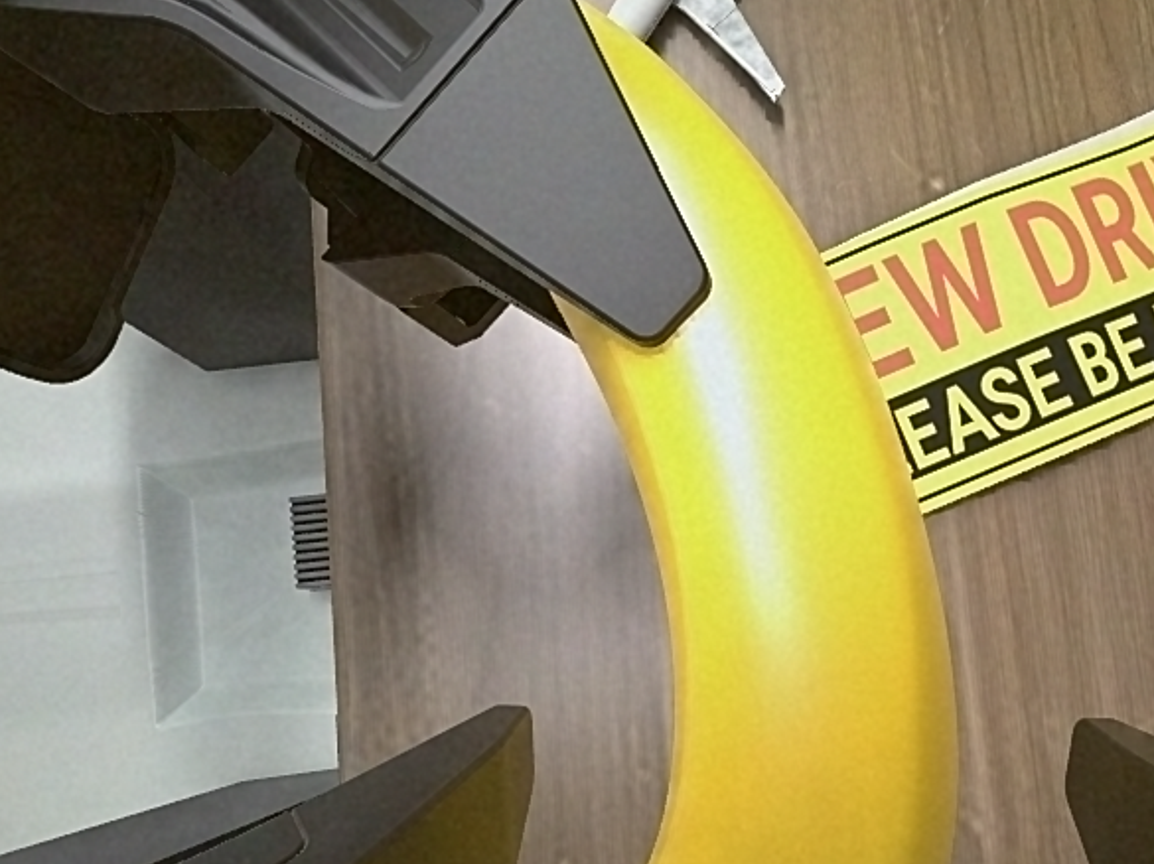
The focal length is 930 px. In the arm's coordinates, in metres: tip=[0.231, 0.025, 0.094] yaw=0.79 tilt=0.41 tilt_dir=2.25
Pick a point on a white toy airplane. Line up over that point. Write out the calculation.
White toy airplane: at (713, 6)
Spot straight below the gripper: (776, 736)
Offset right in the image ≈ -0.006 m
Offset up in the image ≈ 0.245 m
Image right, in the arm's axes = (cos(yaw), sin(yaw)) = (cos(0.79), sin(0.79)) = (0.704, 0.710)
Image up, in the arm's axes = (-sin(yaw), cos(yaw)) = (-0.710, 0.704)
Move = offset right · image right + offset up · image up = -0.006 · (0.704, 0.710) + 0.245 · (-0.710, 0.704) = (-0.178, 0.168) m
Goal = tip + move = (0.231, 0.025) + (-0.178, 0.168) = (0.053, 0.193) m
Distance to move = √((-0.178)² + 0.168²) = 0.245 m
Lined up to begin with (within 0.02 m)? 0.245 ≥ 0.02, so no
